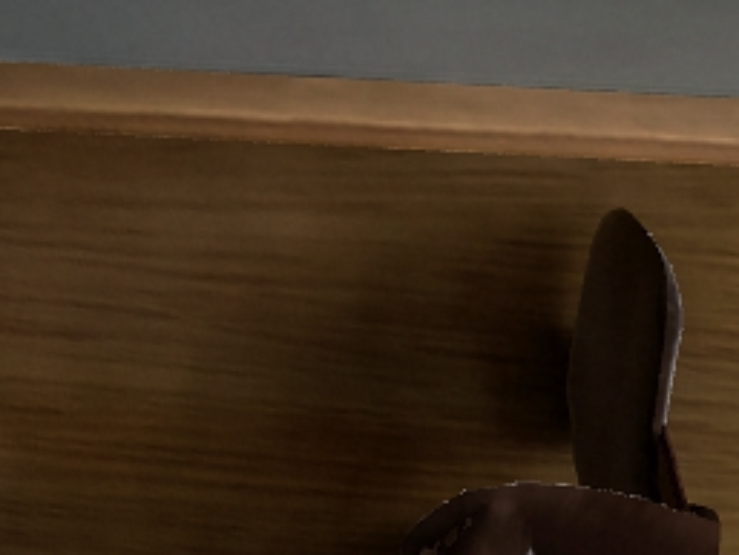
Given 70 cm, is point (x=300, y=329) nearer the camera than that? yes
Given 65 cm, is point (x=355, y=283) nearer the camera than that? yes
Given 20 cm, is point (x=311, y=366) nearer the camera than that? no
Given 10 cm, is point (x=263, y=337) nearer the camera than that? no
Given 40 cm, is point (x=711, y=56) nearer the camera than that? yes
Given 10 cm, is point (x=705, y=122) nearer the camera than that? no
